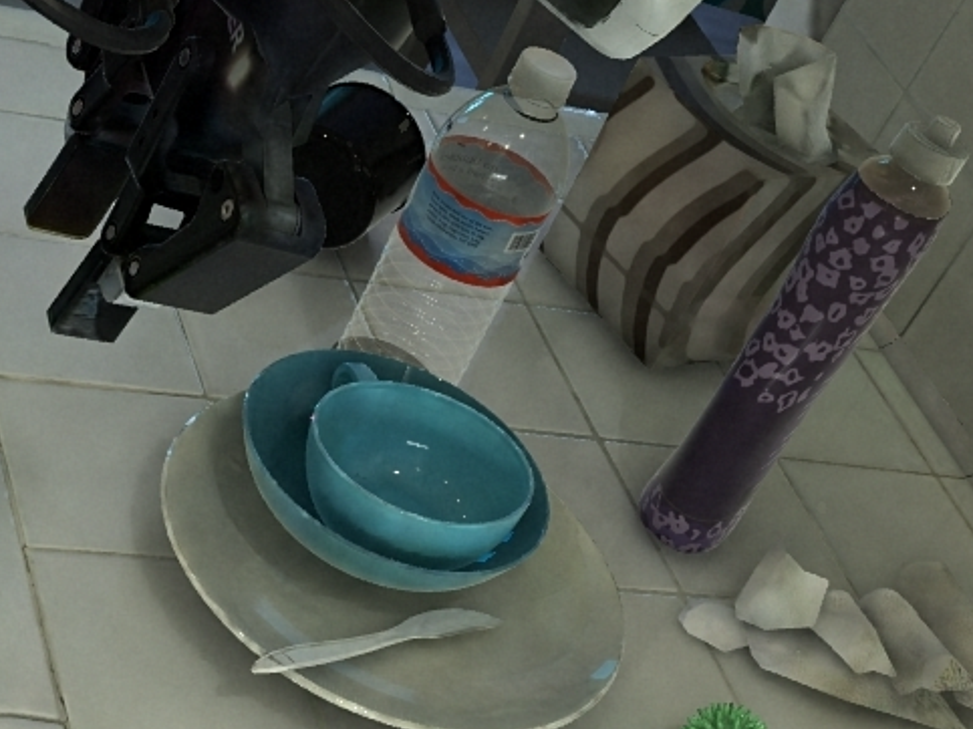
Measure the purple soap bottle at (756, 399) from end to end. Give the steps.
Real size ≈ 21.4 cm
Opposite edges: (658, 540), (913, 175)
Size in the image = √((913 − 658)² + (540 − 175)²) = 445 px
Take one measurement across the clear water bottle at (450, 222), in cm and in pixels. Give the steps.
Real size ≈ 6.1 cm
Opposite edges: (405, 203), (527, 255)
Size in the image = √((527 − 405)² + (255 − 203)²) = 133 px
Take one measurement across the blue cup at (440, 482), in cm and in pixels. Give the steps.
Real size ≈ 9.8 cm
Opposite edges: (308, 438), (525, 511)
Size in the image = √((525 − 308)² + (511 − 438)²) = 229 px
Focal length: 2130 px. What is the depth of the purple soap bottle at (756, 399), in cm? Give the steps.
Depth = focal length × real size ÷ size in the image = 2130 × 21.4 ÷ 445 = 102.4 cm
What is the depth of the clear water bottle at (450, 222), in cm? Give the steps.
Depth = focal length × real size ÷ size in the image = 2130 × 6.1 ÷ 133 = 97.7 cm
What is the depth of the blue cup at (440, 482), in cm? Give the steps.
Depth = focal length × real size ÷ size in the image = 2130 × 9.8 ÷ 229 = 91.2 cm
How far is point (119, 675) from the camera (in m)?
0.863
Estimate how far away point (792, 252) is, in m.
1.159
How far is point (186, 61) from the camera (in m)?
0.554
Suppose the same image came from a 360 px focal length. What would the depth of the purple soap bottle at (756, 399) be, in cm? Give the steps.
Depth = focal length × real size ÷ size in the image = 360 × 21.4 ÷ 445 = 17.3 cm
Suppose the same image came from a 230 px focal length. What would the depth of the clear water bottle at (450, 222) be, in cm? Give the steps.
Depth = focal length × real size ÷ size in the image = 230 × 6.1 ÷ 133 = 10.5 cm
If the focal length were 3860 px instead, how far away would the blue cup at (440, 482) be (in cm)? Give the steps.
Depth = focal length × real size ÷ size in the image = 3860 × 9.8 ÷ 229 = 165.2 cm
